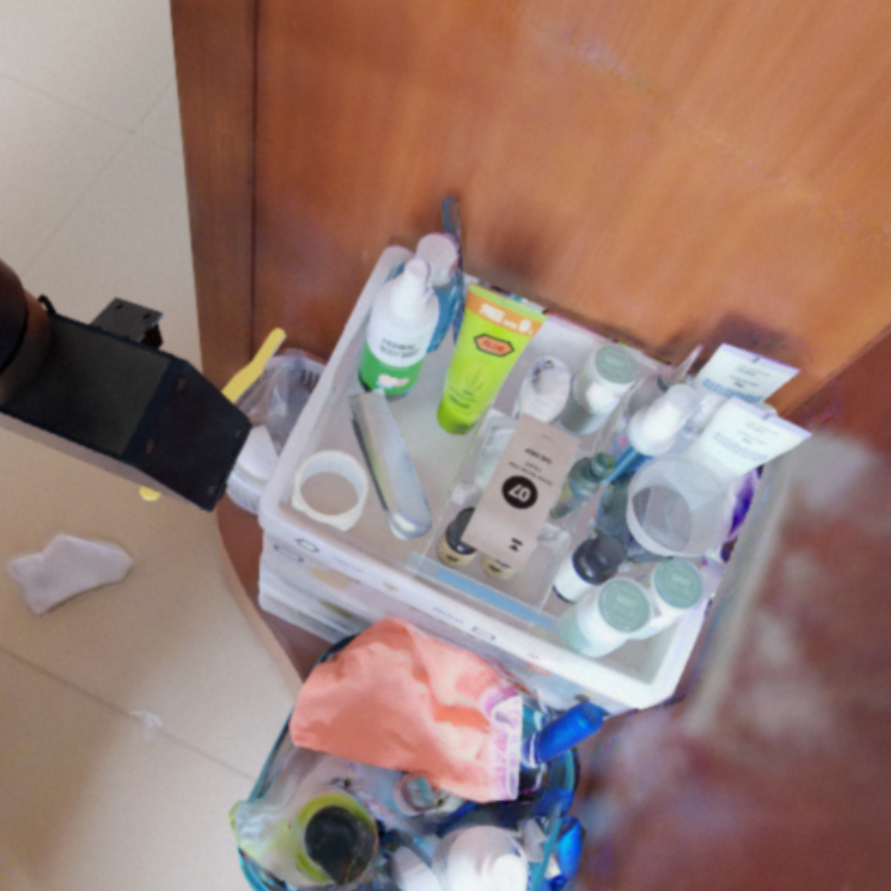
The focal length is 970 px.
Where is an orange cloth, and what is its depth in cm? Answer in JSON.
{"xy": [400, 671], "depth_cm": 65.3}
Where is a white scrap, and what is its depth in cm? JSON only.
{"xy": [69, 562], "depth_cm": 94.6}
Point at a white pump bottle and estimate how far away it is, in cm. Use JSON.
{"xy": [473, 869], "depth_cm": 59.4}
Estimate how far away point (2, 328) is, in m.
0.333
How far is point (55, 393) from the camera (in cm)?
35.6
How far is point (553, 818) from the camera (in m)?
0.651
